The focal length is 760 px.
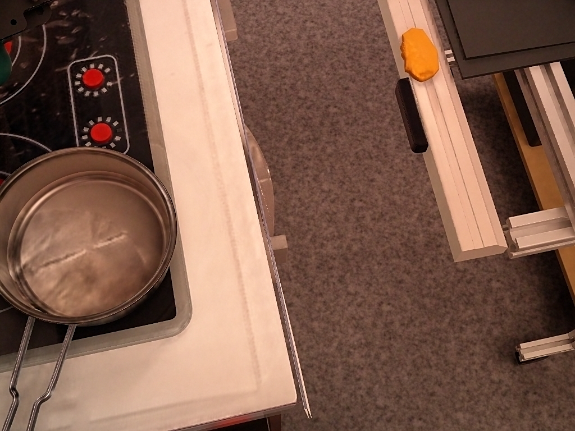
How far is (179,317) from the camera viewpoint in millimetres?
398

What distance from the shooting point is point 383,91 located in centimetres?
118.5

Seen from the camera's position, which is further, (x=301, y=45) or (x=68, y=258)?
(x=301, y=45)

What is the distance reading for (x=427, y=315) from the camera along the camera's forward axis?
41.62 inches

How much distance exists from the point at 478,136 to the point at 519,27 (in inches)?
28.13

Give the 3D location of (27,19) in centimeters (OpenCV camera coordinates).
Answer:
(-11.4, -8.6, 33.3)

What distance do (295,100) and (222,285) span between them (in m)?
0.80

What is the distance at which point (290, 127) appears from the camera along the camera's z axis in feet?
3.81

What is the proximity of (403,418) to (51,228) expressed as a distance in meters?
0.71

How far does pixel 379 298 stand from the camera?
3.495 feet

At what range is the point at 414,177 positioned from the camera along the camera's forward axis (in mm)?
1133

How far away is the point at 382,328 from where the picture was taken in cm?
105.0

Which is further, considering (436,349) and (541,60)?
(436,349)

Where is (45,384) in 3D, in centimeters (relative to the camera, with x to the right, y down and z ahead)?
(-12.4, 8.7, 39.0)

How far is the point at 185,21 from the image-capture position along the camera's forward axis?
47.0 centimetres

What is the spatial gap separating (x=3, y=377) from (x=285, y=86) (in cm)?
85.8

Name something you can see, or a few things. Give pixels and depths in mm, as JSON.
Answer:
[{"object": "silver metal pot", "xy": [62, 269], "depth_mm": 406}]

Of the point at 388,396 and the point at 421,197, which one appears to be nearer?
the point at 388,396
